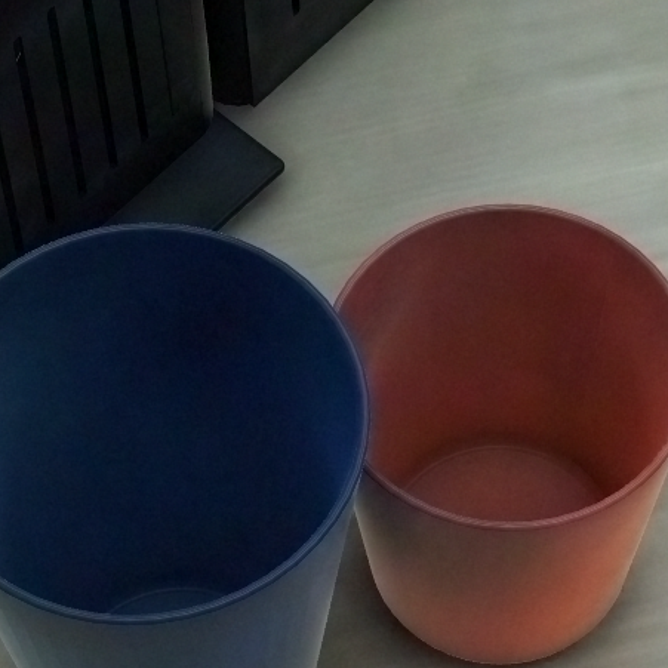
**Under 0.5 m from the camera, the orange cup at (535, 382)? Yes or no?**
No

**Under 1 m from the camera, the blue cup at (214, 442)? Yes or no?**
Yes

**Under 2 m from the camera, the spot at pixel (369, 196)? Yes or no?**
Yes

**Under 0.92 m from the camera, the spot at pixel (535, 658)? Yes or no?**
Yes

